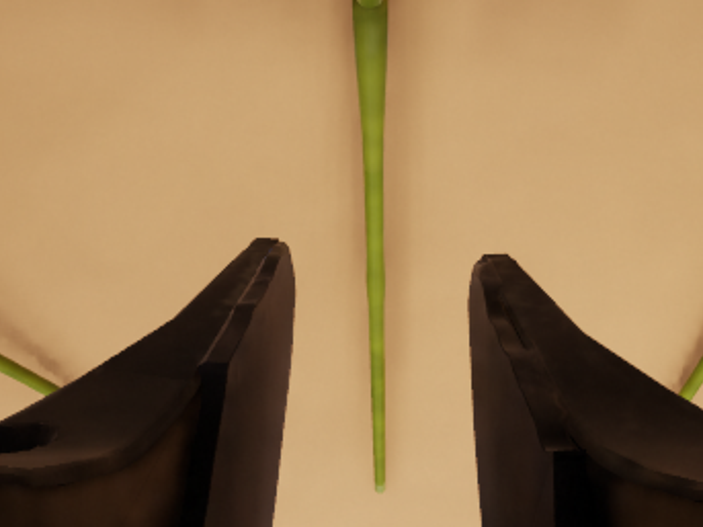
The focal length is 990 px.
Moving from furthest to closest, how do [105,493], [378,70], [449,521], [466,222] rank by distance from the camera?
[449,521] → [466,222] → [378,70] → [105,493]

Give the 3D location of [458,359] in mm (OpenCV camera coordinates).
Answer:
(30, 27, 277)

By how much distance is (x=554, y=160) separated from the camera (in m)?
0.21

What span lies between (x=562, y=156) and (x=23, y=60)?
0.352ft

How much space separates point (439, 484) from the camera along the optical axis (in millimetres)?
352

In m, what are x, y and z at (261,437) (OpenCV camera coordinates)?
(-0.011, 0.022, 0.124)

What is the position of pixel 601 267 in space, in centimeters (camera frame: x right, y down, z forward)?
(6.1, 0.1, 23.8)

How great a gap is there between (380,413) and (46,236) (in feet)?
0.36

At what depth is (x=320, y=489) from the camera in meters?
0.36

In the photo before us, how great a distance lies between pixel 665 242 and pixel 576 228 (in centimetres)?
2.2

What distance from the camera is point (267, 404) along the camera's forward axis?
0.13m

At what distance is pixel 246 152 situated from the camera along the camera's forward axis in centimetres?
20.7

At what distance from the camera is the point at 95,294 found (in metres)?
0.25

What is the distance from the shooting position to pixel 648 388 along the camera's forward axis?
9.5 centimetres

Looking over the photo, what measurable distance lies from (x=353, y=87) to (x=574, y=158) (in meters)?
0.05

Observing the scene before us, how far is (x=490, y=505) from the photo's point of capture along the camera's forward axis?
12.6cm

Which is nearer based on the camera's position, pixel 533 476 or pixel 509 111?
pixel 533 476

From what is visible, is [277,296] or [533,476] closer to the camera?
[533,476]

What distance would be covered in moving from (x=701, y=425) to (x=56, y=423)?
0.06 metres

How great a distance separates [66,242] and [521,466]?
16.2 cm

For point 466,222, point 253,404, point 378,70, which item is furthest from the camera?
point 466,222

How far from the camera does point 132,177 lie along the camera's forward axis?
0.21 m

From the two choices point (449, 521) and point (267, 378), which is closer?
point (267, 378)
